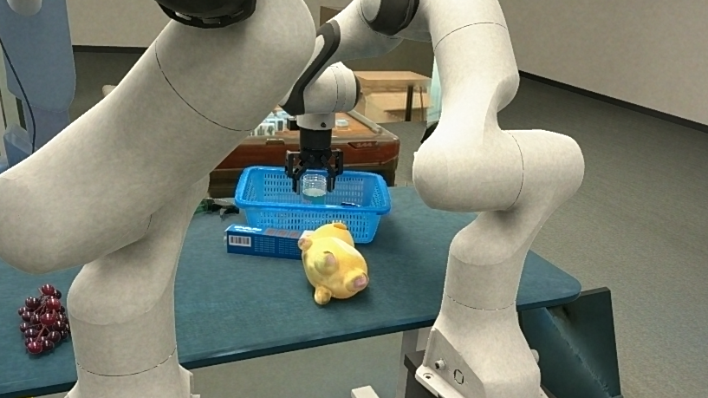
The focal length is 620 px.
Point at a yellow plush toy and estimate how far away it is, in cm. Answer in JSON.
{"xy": [327, 248], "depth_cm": 116.6}
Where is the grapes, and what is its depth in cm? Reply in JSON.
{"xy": [45, 343], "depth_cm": 96.0}
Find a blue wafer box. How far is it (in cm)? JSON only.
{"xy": [250, 238], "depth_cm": 132.5}
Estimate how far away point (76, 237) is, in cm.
56.0
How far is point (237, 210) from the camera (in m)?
1.535
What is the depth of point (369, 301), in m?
1.210
